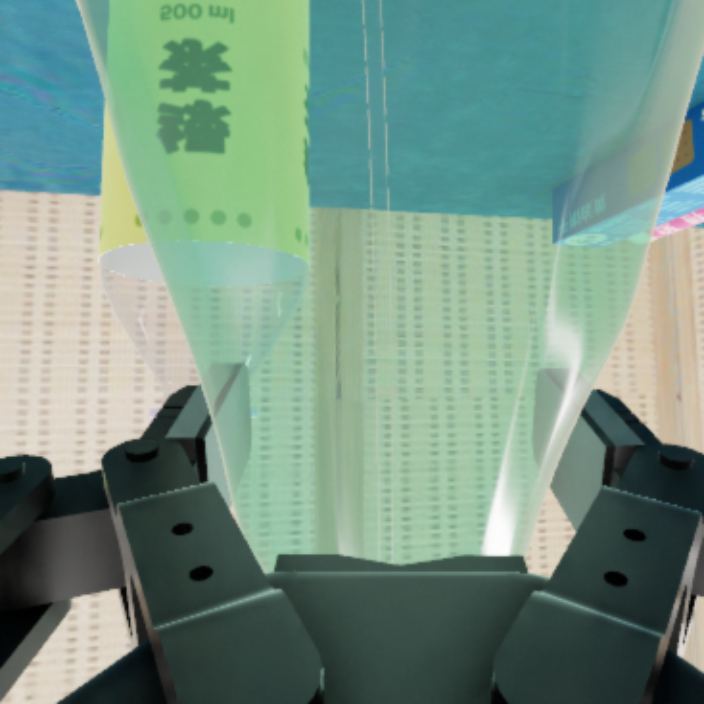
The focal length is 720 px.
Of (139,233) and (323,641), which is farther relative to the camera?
(139,233)

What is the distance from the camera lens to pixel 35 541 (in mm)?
108

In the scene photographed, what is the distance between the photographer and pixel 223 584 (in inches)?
3.04

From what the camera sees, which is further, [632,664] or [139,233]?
[139,233]

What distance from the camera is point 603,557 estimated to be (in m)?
0.080

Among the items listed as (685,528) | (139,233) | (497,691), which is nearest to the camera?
(497,691)

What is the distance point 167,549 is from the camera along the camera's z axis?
8.3cm

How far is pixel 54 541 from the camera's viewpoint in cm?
10.8

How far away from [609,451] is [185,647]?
0.076 metres

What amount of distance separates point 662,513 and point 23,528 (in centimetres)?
8.5

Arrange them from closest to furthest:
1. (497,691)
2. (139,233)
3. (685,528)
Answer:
(497,691) < (685,528) < (139,233)

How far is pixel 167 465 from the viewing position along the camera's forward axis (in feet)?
0.363

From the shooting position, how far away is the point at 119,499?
10.2 cm

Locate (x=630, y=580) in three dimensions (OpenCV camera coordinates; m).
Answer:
(0.029, 0.024, 0.076)

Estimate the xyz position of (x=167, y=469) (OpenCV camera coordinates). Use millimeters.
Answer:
(-27, 17, 110)

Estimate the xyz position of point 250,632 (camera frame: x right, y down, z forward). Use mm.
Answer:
(-9, 25, 67)

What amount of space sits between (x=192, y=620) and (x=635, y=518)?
0.052 m

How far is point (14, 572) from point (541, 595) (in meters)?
0.077

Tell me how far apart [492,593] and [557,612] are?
0.016 metres

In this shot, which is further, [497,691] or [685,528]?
[685,528]

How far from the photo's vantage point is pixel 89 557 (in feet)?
0.364

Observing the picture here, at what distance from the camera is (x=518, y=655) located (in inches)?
2.50

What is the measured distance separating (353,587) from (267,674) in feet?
0.079
